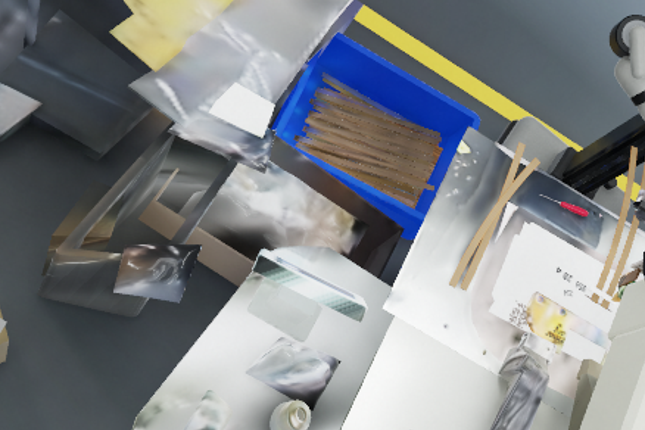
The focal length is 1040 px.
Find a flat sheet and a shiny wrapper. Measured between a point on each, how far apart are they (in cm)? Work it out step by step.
Flat sheet: pixel (551, 290), depth ≈ 240.8 cm
Shiny wrapper: pixel (301, 373), depth ≈ 220.0 cm
Offset across the image ≈ 59.1 cm
Depth offset = 240.8 − 220.0 = 20.8 cm
Distance = √(offset across the image² + depth offset²) = √(59.1² + 20.8²) = 62.7 cm
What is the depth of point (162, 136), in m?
2.601
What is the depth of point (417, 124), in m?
3.383
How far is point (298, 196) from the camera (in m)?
2.988
